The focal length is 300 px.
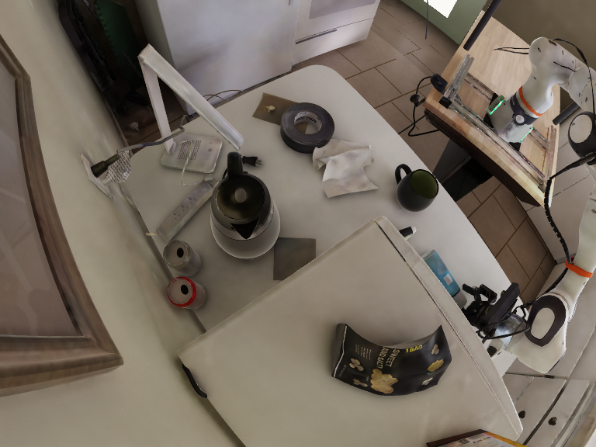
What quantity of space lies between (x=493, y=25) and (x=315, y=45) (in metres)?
1.169

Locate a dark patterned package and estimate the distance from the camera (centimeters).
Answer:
[375, 365], 35.4 centimeters

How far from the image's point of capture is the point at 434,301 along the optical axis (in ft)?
1.457

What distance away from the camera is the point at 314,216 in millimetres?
800

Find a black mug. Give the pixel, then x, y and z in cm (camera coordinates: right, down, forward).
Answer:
(415, 186), at (34.3, -10.8, 84.1)

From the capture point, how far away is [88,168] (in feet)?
1.673

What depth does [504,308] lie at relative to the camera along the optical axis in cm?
55.2

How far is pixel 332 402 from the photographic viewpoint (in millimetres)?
381

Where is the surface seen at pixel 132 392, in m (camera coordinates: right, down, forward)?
(-0.156, 0.159, 0.227)

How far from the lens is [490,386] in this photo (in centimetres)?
40.2

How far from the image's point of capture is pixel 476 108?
0.939m

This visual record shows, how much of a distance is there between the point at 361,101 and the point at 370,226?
63.8 centimetres

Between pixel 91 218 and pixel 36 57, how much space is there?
444 mm

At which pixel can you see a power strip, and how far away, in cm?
(167, 233), 71.3 cm

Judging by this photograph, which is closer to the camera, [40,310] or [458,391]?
[40,310]

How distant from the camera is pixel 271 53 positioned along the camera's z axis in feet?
5.176

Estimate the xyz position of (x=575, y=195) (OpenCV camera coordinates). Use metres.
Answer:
(1.669, -0.170, 1.291)

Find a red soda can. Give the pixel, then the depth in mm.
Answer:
(191, 296), 591 mm

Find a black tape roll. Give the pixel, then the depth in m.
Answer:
[309,112], 0.852 m

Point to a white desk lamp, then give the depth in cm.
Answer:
(153, 63), 47.9 cm

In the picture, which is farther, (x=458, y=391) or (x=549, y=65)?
(x=549, y=65)

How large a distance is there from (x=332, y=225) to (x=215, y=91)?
123.5 cm

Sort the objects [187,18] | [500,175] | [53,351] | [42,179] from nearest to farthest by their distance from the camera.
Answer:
1. [53,351]
2. [42,179]
3. [500,175]
4. [187,18]
